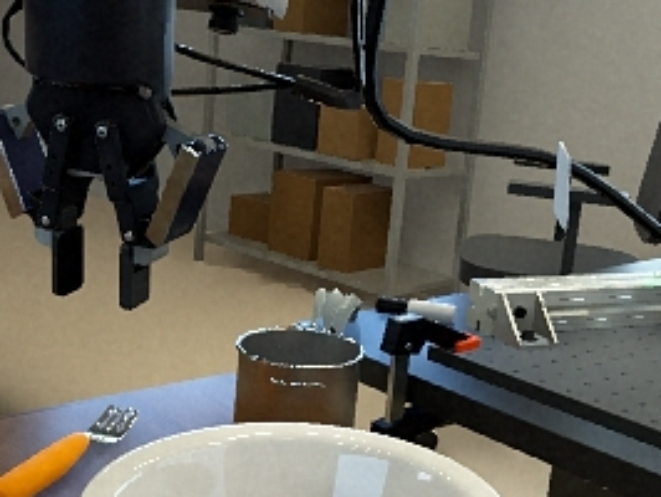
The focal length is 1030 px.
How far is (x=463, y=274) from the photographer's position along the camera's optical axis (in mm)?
2400

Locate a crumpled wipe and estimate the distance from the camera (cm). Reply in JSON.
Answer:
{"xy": [324, 306], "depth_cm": 91.9}

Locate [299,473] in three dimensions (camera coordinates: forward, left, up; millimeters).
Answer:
(585, 17, -126)

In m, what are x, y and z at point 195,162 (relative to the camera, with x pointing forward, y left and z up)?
(0.528, 0.068, 0.044)

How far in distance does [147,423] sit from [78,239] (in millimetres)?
213

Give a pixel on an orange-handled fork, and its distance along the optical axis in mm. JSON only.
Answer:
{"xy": [21, 480], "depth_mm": 623}

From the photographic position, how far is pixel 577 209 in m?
2.185

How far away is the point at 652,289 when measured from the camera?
3.151ft

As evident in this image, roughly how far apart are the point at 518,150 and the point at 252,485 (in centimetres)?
80.9

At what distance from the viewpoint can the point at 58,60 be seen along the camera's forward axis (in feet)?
1.699

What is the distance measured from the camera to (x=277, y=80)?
67.6 centimetres

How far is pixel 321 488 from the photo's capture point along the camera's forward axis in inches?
23.01

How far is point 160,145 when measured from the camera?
1.832 feet

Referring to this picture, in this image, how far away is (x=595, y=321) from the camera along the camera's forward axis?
942 millimetres

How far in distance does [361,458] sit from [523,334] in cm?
34.2

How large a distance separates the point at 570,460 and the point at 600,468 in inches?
0.99
